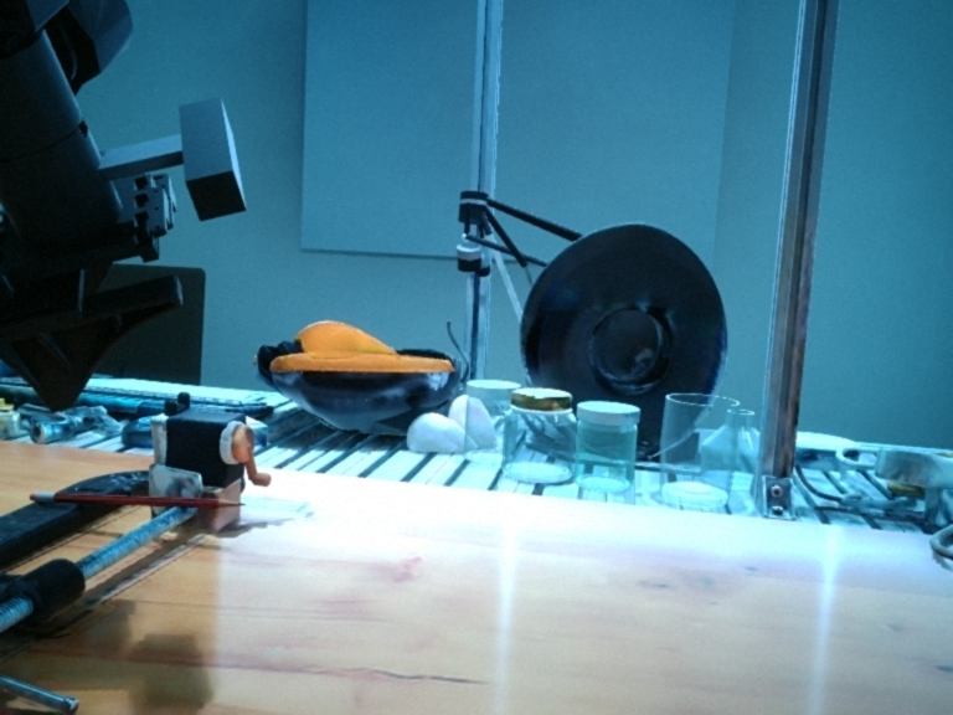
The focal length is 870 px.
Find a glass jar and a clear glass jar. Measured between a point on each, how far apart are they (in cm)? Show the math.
Glass jar: pixel (524, 445), depth ≈ 88.4 cm
Clear glass jar: pixel (711, 448), depth ≈ 81.5 cm
Offset across the image ≈ 17.2 cm
Depth offset = 88.4 − 81.5 = 6.9 cm
Total distance = √(offset across the image² + depth offset²) = √(17.2² + 6.9²) = 18.5 cm
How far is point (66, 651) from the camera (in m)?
0.473
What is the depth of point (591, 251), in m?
0.997
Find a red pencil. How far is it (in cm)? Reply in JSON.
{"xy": [170, 503], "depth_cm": 64.8}
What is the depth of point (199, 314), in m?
2.294
